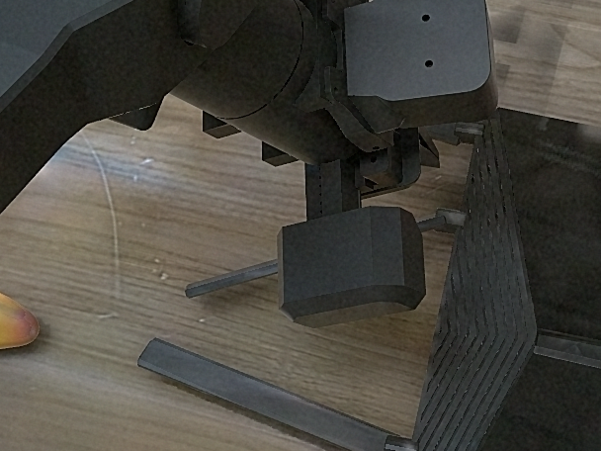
The spot at <299, 199> has a depth from the camera of 0.651 m.
Relative to the camera, the spot at <385, 284> sits at a depth of 0.478 m.
Measured point to point, the spot at <375, 352> and the spot at <299, 199> are 0.099 m apart.
The spot at <493, 383> appears at a camera distance of 0.554 m.
The 3D distance between the spot at <493, 383> and the spot at <469, 405> comes to 0.015 m.
Going straight from the spot at <385, 284> to the spot at <469, 308> covers 0.109 m.
The depth at the spot at <592, 321> is 0.561 m.
The camera sees the spot at <375, 352> at a depth of 0.604 m.
